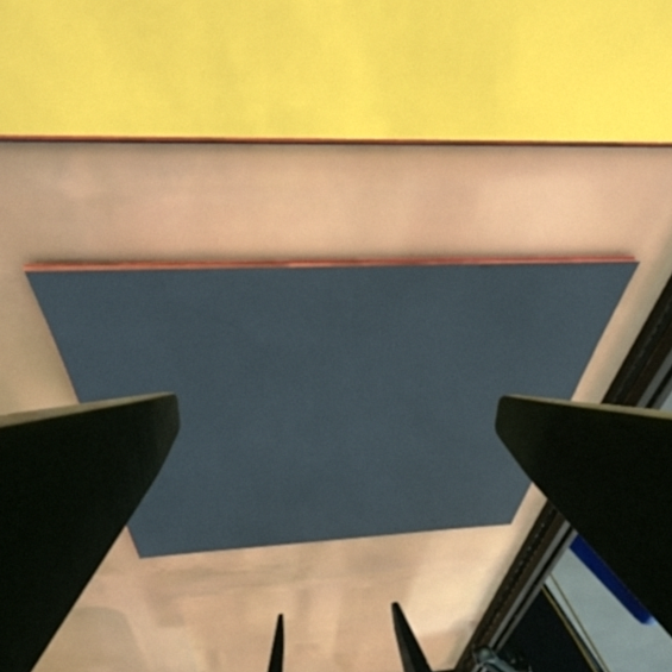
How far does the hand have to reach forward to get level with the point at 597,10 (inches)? 2.9 inches
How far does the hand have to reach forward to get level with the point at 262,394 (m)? 0.100 meters
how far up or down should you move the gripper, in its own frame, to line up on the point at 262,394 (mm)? down: 44 millimeters
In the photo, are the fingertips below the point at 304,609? no
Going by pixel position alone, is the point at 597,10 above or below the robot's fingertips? above
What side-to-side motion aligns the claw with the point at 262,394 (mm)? left: 34 millimeters
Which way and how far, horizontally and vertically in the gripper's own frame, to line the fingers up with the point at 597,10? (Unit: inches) right: 4.0 inches, then up: 5.0 inches
